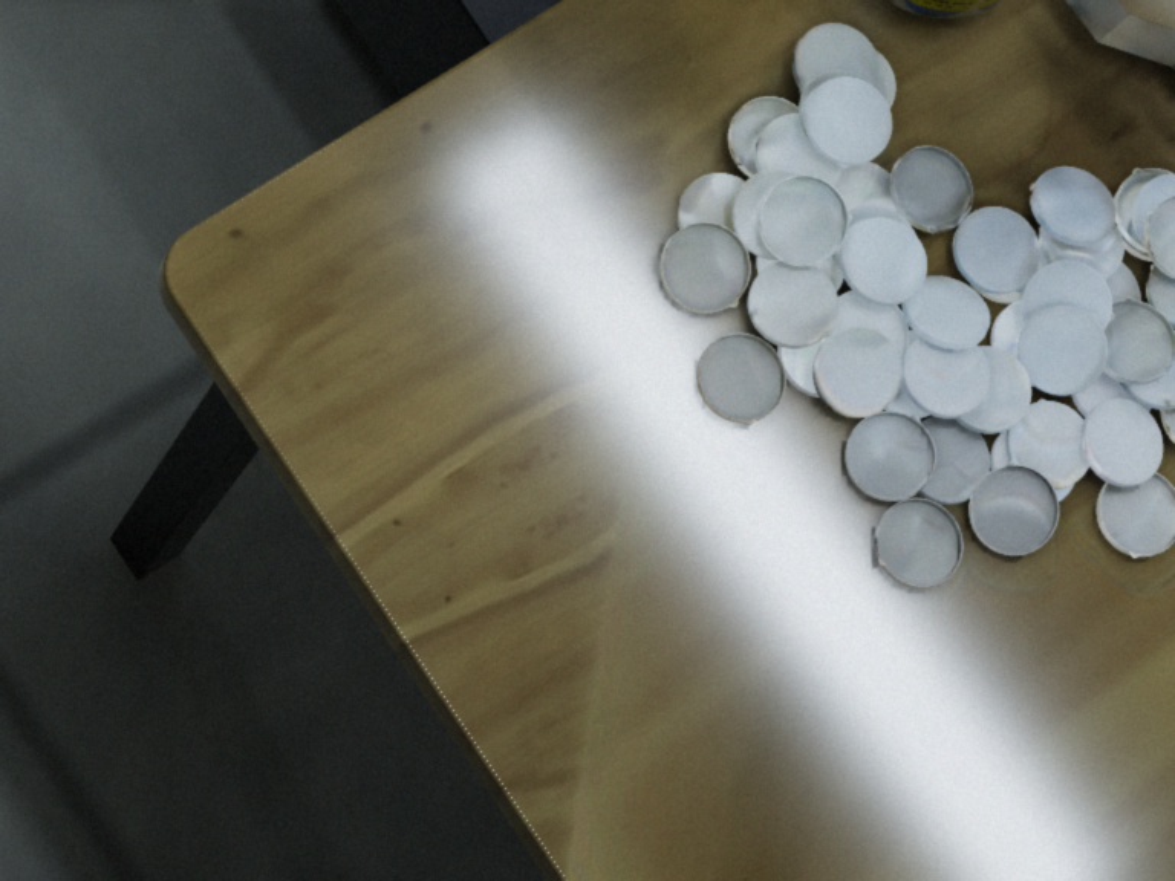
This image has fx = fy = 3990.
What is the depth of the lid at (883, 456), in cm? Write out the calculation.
Actual size ≈ 5.5 cm
Endpoints: (844, 456), (935, 456)
Apparent size = 935 - 844 = 91 px
Distance = focal length * actual size / apparent size = 3990 * 5.5 / 91 = 241.2 cm
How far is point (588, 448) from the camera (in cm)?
235.4
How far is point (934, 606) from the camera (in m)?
2.39
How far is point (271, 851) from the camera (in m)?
3.01
